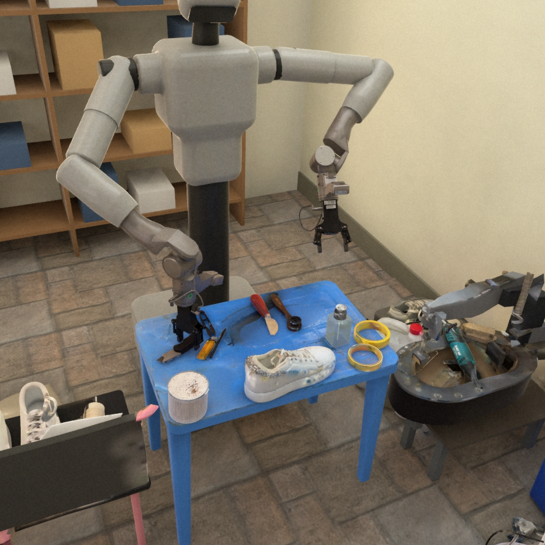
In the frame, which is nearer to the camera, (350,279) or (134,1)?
(134,1)

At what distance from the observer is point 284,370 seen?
1404mm

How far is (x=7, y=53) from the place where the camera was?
263.1cm

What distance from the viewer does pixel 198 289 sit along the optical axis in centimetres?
150.6

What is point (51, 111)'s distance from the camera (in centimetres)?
254.1

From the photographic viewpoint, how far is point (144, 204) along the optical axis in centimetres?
297.5

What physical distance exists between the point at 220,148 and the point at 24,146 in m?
1.36

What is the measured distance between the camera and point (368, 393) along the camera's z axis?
1.67 meters

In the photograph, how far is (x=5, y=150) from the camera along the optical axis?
2557mm

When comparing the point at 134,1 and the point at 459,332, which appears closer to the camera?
the point at 459,332

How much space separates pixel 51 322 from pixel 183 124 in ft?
4.50

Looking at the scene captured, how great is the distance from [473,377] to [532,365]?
0.21 m

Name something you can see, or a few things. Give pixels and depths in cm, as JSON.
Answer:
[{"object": "yellow tape roll", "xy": [380, 356], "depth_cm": 155.9}, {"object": "white sneaker", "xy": [285, 367], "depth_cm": 140.7}, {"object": "dark grey basin", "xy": [493, 413], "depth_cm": 185.8}]

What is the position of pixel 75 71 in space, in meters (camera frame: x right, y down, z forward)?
(-0.852, -0.871, 2.505)

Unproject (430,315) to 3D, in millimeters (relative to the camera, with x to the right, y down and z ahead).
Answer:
(427, 118, 1567)

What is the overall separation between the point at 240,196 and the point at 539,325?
1.83m

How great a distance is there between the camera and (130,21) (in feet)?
9.10

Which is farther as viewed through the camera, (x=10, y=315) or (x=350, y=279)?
(x=350, y=279)
